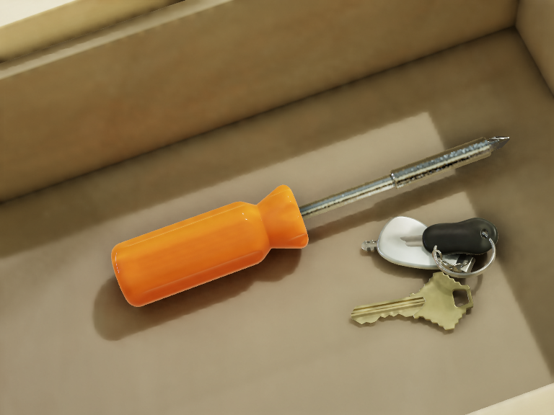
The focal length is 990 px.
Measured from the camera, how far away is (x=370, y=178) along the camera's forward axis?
475 mm

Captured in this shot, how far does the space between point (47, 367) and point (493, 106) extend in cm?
24.6

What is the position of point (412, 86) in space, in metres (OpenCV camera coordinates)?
(0.068, -0.061, 0.494)

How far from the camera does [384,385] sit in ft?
1.412

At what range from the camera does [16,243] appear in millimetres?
483

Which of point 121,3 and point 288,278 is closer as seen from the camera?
point 121,3

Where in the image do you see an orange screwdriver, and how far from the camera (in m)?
(187,247), 0.439 m

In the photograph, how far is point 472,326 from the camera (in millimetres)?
437

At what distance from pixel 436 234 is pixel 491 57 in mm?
106

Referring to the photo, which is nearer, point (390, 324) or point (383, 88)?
point (390, 324)

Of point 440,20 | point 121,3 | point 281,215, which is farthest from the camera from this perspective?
point 440,20

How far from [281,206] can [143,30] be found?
0.098 m

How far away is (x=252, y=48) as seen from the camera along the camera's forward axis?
45.0cm

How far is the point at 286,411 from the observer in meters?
0.431

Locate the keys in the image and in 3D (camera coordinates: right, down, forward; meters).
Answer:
[418,245], at (0.065, 0.017, 0.450)

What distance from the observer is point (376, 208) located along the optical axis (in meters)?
0.468

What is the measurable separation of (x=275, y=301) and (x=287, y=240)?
0.031 m

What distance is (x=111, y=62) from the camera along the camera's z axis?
427 millimetres

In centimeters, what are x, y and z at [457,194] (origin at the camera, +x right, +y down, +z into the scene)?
(8.5, -0.6, 46.5)
